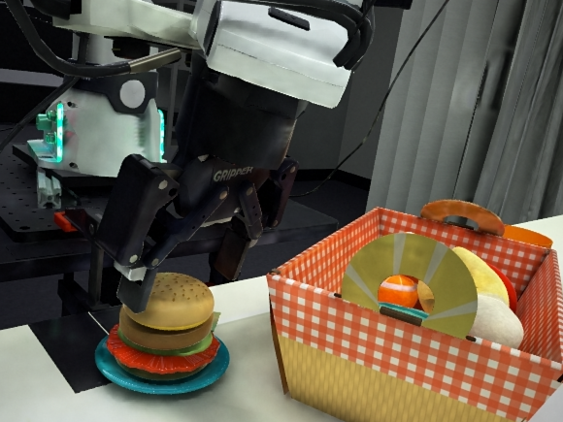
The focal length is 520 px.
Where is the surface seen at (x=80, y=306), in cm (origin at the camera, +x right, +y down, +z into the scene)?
(-21.3, 10.0, 55.3)

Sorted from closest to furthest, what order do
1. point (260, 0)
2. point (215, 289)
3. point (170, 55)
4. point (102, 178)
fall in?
point (260, 0), point (170, 55), point (215, 289), point (102, 178)

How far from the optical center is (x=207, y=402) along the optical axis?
14.33 inches

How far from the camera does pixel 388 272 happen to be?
317 millimetres

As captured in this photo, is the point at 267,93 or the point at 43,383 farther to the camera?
the point at 43,383

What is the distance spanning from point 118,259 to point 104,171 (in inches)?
16.51

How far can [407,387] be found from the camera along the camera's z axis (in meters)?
0.327

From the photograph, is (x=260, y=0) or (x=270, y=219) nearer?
(x=260, y=0)

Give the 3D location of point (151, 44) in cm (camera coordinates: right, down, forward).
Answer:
(-8.3, -10.6, 33.3)

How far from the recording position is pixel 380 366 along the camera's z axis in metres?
0.331

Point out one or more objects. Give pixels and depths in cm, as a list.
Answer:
- checkered box [372,381]: 33.9 cm
- toy burger [173,355]: 37.0 cm

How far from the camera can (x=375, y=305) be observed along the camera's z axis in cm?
31.7

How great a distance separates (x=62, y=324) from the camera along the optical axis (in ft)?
1.422

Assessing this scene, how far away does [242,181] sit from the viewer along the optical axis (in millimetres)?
343

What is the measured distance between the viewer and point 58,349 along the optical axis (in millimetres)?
397

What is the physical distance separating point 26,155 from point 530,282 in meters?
0.659

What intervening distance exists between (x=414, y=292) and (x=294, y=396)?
0.184 meters

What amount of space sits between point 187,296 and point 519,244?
1.111ft
